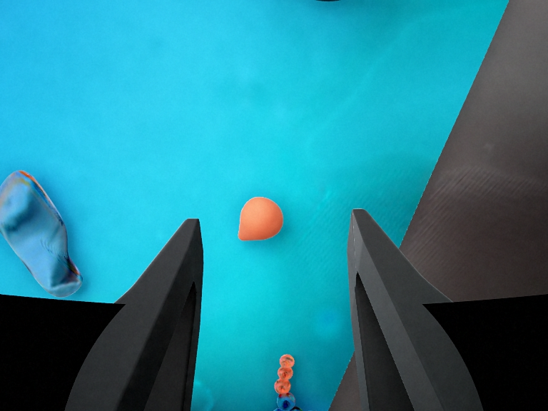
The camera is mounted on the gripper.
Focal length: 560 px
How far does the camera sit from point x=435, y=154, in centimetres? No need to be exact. 17 centimeters
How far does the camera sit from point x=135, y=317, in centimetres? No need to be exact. 9 centimeters
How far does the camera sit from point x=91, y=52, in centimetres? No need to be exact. 17 centimeters
